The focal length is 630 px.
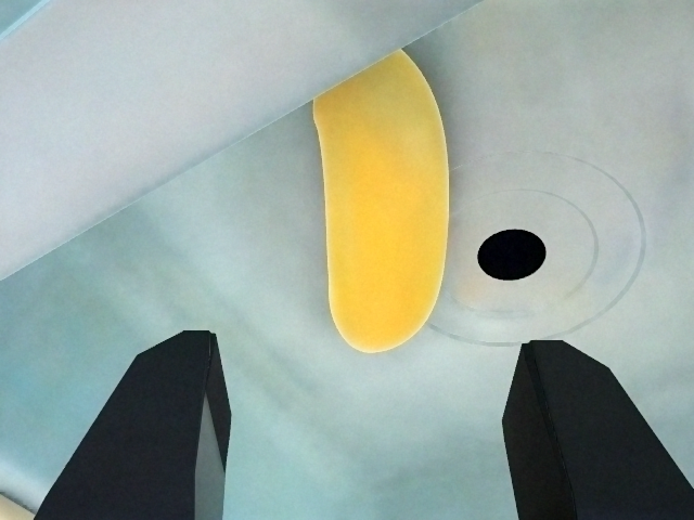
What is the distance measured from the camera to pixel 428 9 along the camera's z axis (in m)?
0.069

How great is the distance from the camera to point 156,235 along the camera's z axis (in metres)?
0.166

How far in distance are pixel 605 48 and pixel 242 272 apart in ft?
0.341

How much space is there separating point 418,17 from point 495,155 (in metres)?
0.082

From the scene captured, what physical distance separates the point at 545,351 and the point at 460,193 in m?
0.066

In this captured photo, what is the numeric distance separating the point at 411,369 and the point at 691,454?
0.275ft

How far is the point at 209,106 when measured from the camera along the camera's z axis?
78 millimetres

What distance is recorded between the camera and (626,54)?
0.130m

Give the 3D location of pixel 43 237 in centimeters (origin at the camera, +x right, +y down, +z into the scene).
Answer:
(-4.5, -0.3, 9.3)

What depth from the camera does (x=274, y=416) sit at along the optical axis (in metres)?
0.208

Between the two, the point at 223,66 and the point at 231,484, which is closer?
the point at 223,66

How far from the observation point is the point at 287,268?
0.171m

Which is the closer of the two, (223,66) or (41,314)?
(223,66)

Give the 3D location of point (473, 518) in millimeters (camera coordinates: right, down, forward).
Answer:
(41, 85, 205)

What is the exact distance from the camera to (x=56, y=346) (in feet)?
0.496

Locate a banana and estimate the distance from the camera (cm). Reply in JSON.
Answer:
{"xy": [389, 168], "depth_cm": 11.8}

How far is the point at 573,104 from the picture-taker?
0.137 metres

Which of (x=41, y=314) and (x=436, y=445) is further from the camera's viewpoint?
(x=436, y=445)
